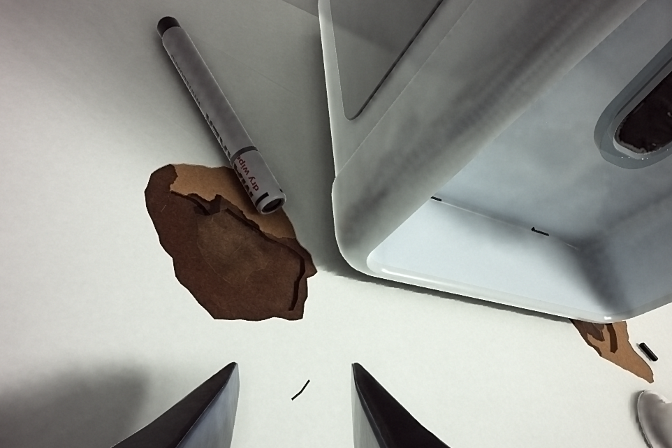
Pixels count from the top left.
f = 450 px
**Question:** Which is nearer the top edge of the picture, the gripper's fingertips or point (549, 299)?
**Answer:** point (549, 299)

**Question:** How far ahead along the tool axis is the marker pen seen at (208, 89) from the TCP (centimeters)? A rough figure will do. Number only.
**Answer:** 15

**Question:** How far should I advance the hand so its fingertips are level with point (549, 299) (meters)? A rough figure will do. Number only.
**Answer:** 0.15

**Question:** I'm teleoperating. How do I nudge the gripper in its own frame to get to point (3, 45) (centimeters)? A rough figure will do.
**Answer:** left 14, then up 10, then forward 12

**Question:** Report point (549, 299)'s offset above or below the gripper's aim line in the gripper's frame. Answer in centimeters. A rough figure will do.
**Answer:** down 5

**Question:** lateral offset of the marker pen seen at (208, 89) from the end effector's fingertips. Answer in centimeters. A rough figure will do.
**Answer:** left 5

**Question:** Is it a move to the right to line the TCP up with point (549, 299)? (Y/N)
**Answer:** Y

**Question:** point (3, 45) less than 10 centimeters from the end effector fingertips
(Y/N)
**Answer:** N

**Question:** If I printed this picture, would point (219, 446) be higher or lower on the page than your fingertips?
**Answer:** lower

